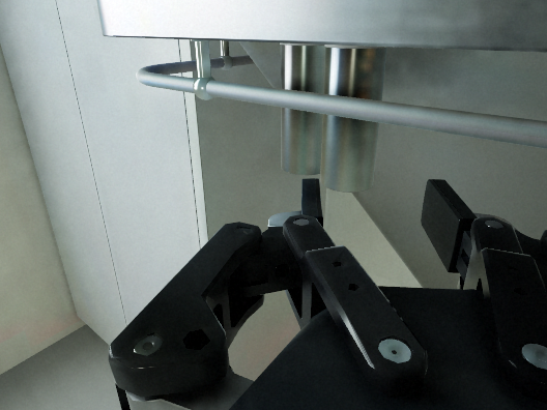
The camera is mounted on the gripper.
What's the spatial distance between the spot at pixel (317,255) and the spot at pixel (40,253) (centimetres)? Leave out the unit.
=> 110.7
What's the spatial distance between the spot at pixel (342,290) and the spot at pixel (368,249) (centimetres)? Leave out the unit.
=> 73.0
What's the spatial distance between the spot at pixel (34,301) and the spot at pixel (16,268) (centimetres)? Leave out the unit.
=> 11.6
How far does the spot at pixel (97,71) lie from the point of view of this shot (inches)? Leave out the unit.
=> 23.2
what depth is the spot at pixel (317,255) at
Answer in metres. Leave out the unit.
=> 0.098
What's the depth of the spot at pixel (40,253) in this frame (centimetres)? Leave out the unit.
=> 100.9
